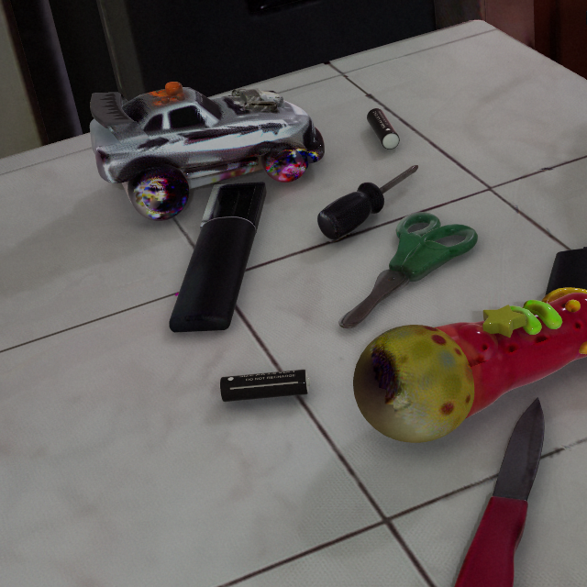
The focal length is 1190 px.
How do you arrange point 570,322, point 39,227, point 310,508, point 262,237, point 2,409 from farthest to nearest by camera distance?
1. point 39,227
2. point 262,237
3. point 2,409
4. point 570,322
5. point 310,508

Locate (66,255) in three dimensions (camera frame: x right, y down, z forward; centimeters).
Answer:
(-15.9, -2.7, 83.4)

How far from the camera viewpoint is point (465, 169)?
859 millimetres

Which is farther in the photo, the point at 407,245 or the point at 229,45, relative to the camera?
the point at 229,45

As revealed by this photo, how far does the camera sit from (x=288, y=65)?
6.845ft

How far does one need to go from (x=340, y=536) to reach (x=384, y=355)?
3.59 inches

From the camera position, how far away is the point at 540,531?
1.822 ft

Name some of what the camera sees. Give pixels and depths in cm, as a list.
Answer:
- green handled scissors (419, 255): 75.5 cm
- red handled paring knife (513, 492): 57.0 cm
- red toy (446, 374): 58.5 cm
- silver toy car (184, 126): 84.3 cm
- black battery (379, 122): 91.1 cm
- black stubby screwdriver (347, 217): 78.9 cm

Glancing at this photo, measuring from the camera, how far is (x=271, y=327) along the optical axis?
725 millimetres

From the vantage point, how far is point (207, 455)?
0.633 meters

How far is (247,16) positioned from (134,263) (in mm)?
1284

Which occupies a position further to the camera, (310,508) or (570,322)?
(570,322)

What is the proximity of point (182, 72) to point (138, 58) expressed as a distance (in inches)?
3.25

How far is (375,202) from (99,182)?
0.236 m

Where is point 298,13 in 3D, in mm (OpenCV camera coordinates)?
(9, -482, 2047)

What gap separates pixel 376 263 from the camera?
0.769 metres

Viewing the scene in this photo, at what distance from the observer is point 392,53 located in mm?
1056

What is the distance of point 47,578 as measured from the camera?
1.882ft
